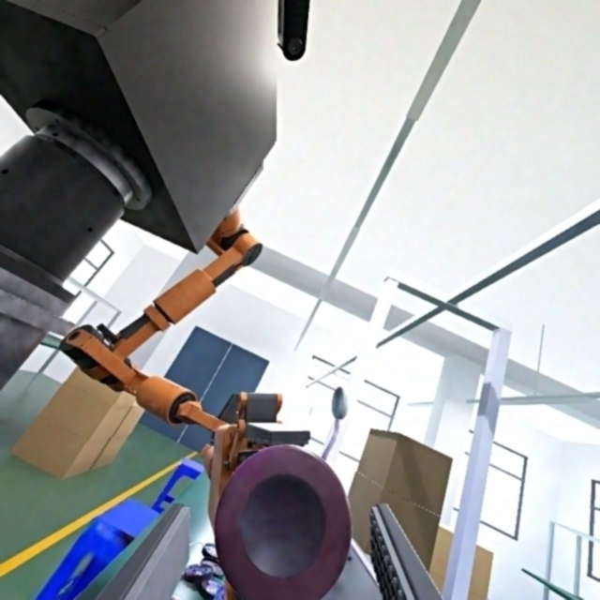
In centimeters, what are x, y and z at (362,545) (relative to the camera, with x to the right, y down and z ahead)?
(29.9, 117.6, 141.0)

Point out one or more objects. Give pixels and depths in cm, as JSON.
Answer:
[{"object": "white post", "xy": [383, 304], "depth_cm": 103.7}]

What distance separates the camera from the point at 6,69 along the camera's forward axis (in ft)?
0.84

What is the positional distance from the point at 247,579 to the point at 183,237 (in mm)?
380

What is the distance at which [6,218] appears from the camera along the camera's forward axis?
0.787ft

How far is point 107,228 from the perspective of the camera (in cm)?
31.4

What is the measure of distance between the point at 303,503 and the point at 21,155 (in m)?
0.35

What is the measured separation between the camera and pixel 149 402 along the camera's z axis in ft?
1.63

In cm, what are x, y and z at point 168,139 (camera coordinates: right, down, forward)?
(-12.8, -15.6, 28.5)

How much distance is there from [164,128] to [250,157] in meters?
0.21

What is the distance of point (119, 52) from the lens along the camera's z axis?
0.21 metres

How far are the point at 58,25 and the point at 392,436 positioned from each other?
186.2cm

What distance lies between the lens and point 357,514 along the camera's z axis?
63.03 inches

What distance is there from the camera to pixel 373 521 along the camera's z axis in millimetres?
109

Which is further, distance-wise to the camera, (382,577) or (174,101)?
(174,101)

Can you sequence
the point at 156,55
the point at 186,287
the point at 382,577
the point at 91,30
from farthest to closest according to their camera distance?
the point at 186,287
the point at 156,55
the point at 91,30
the point at 382,577

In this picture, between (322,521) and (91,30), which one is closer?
(322,521)

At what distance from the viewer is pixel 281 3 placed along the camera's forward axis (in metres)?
0.46
